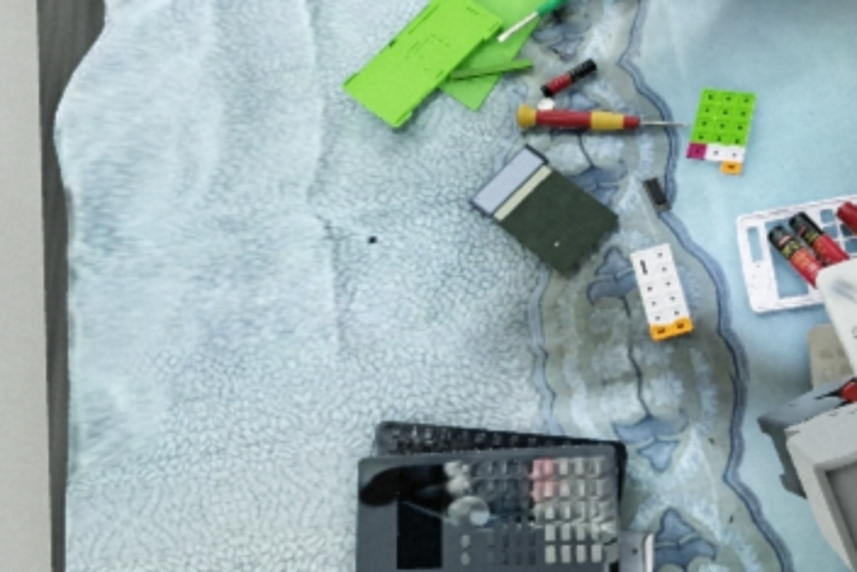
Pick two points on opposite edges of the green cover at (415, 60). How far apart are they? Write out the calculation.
Actual size ≈ 11.5 cm
Opposite edges: (367, 109), (474, 2)
Size in pixels = sqrt((474 - 367)^2 + (109 - 2)^2) = 151 px
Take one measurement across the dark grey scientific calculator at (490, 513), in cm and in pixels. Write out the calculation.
Actual size ≈ 16.1 cm
Opposite edges: (355, 518), (618, 510)
Size in pixels = sqrt((618 - 355)^2 + (518 - 510)^2) = 263 px
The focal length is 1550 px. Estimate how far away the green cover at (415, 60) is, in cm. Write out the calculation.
Depth = focal length * actual size / size in pixels = 1550 * 11.5 / 151 = 118.0 cm
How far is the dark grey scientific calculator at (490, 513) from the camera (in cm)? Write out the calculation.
Depth = focal length * actual size / size in pixels = 1550 * 16.1 / 263 = 94.9 cm
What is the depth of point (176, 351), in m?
1.07
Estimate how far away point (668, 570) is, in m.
0.92
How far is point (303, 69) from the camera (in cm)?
117.2
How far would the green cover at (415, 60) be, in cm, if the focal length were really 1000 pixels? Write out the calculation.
Depth = focal length * actual size / size in pixels = 1000 * 11.5 / 151 = 76.2 cm
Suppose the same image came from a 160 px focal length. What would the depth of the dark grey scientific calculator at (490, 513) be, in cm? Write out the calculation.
Depth = focal length * actual size / size in pixels = 160 * 16.1 / 263 = 9.8 cm
